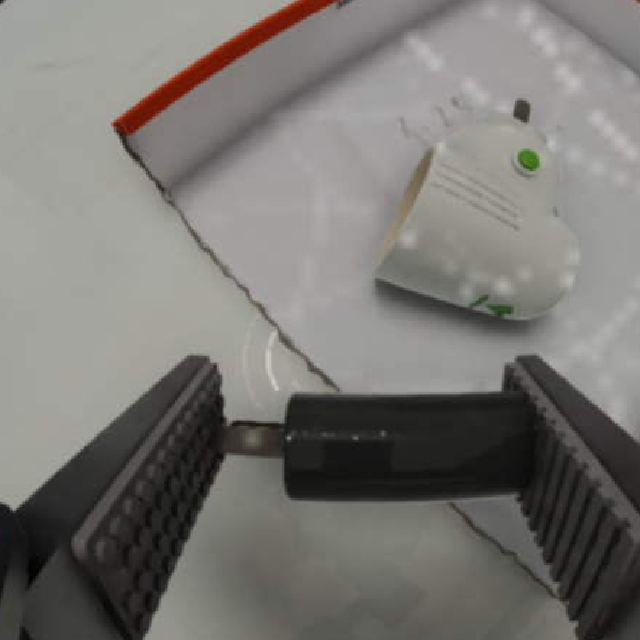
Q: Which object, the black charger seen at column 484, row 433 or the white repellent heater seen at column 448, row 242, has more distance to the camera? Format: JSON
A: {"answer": "white repellent heater"}
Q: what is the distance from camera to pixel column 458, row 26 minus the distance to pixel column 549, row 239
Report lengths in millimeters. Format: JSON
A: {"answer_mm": 70}
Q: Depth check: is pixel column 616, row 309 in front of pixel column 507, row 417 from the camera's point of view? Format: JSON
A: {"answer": false}
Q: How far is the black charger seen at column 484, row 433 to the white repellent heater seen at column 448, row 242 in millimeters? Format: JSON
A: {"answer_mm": 52}
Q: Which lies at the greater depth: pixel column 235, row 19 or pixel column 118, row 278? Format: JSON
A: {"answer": "pixel column 235, row 19"}
